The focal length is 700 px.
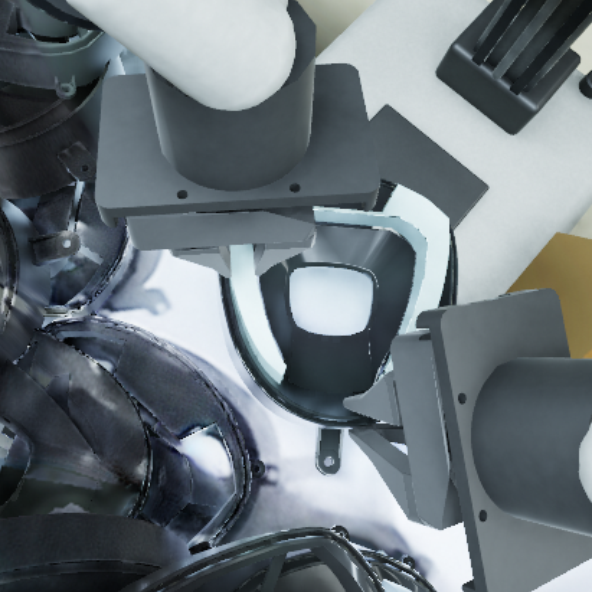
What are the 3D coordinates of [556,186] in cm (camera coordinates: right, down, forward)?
(39.0, -16.5, 105.4)

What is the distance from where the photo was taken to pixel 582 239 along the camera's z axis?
0.927 metres

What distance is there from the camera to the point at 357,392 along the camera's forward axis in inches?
14.32

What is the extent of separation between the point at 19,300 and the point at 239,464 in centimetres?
13.0

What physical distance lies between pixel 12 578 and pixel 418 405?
0.493 ft

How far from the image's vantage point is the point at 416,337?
0.259 m

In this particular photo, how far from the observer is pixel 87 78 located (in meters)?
0.325

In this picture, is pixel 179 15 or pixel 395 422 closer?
pixel 179 15

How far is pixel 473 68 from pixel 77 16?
920 millimetres

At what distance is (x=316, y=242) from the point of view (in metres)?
0.380

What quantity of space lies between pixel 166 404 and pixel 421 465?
0.454ft

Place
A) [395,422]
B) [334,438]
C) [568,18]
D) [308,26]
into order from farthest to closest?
1. [568,18]
2. [334,438]
3. [395,422]
4. [308,26]

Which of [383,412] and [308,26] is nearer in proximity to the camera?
[308,26]

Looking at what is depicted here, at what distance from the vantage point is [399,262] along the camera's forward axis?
14.96 inches

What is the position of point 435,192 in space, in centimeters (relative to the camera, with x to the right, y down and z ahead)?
(20.3, -15.2, 101.8)

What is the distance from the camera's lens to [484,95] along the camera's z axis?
3.366 feet

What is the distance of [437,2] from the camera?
3.613 ft
